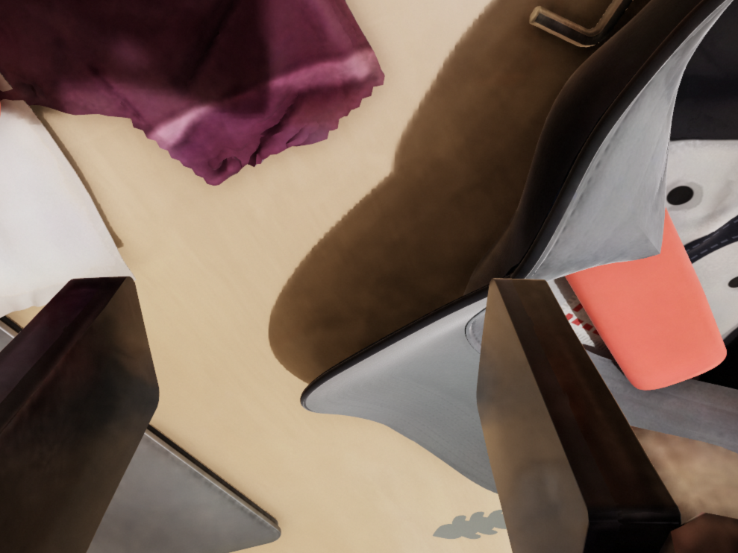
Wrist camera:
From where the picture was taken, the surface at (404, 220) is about 19 centimeters away.
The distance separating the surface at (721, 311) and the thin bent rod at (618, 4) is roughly 15 centimeters.
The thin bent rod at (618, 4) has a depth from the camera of 14 centimeters.
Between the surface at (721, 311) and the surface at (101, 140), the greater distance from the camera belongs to the surface at (721, 311).
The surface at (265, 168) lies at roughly 17 centimeters from the camera.
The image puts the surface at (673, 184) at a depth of 18 centimeters.
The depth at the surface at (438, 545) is 38 centimeters.
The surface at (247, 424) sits 26 centimeters from the camera.
